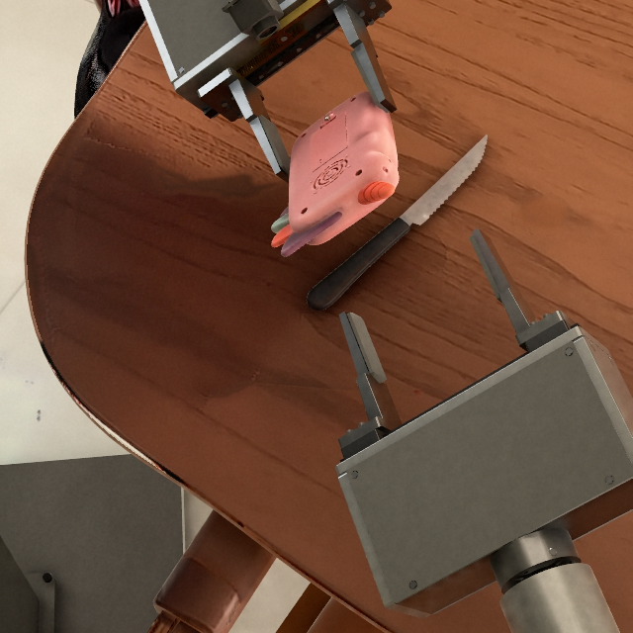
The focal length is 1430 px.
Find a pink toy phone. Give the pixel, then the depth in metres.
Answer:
(370, 127), 0.804 metres

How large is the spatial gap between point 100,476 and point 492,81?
81.0 cm

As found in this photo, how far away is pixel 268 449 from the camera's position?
0.936 m

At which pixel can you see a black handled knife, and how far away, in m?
[330,290], 0.985 m

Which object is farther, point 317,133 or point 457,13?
point 457,13

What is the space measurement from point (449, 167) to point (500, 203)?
48 millimetres

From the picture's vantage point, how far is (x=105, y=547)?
1647mm

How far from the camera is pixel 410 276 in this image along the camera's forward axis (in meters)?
0.999

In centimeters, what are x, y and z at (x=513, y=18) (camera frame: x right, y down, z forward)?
(15.4, -23.2, 111.5)

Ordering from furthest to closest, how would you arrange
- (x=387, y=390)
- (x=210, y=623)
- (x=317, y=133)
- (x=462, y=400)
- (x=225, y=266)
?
(x=225, y=266), (x=210, y=623), (x=317, y=133), (x=387, y=390), (x=462, y=400)

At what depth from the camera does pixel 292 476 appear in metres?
0.926

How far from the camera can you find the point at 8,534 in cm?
166.0

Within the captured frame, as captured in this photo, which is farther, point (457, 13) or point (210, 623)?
point (457, 13)

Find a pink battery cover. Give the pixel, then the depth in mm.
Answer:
[321, 149], 825 mm

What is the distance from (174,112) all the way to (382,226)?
0.188m

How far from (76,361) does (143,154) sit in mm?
177

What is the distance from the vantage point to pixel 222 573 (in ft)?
3.118

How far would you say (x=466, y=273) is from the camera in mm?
999

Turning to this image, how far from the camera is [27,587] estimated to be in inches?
60.90

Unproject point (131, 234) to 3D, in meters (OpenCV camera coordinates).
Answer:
(-0.133, -0.058, 1.026)
